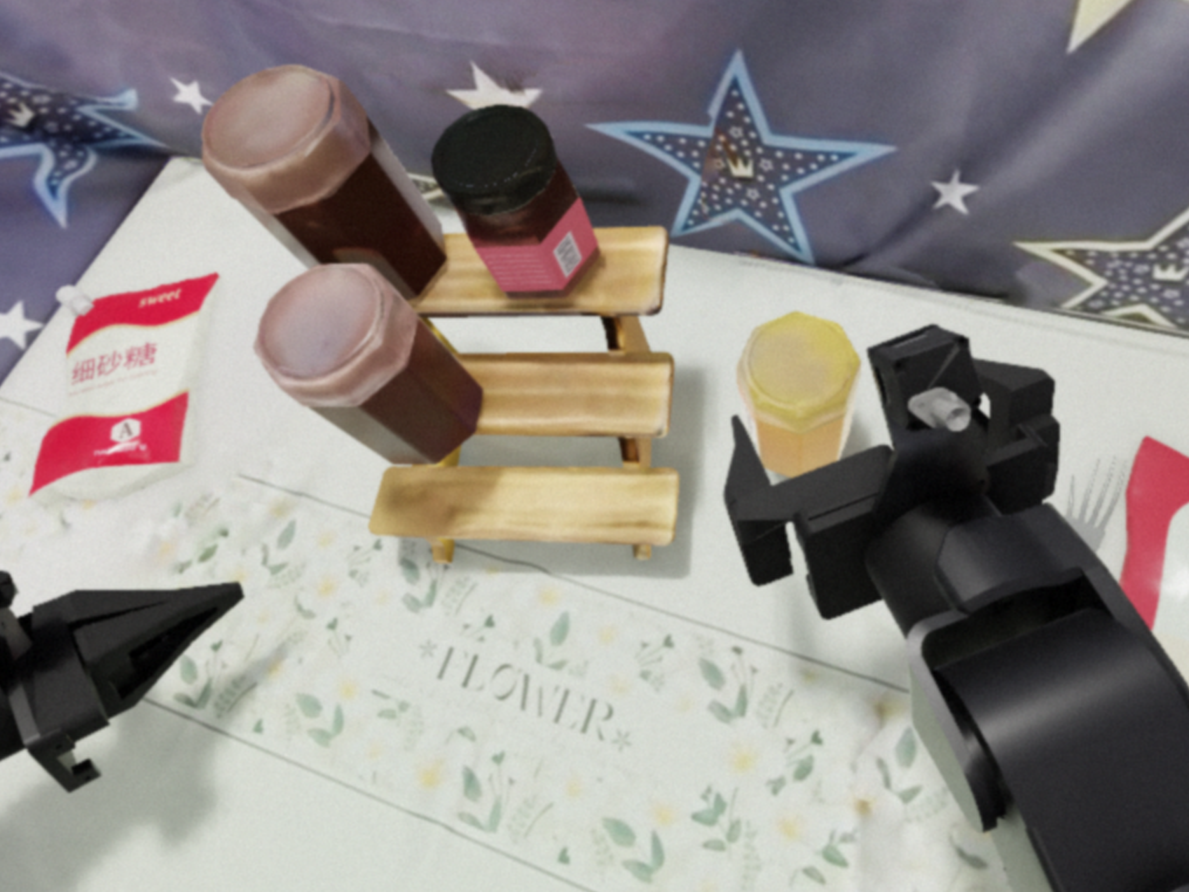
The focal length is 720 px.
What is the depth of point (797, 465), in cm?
46.3
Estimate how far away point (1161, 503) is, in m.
0.44
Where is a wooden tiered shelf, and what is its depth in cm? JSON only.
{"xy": [597, 505], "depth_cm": 44.6}
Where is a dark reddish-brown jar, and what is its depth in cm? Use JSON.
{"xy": [411, 426], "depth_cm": 37.3}
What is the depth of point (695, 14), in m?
0.39
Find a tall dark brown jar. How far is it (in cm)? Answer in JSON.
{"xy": [386, 234], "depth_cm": 36.1}
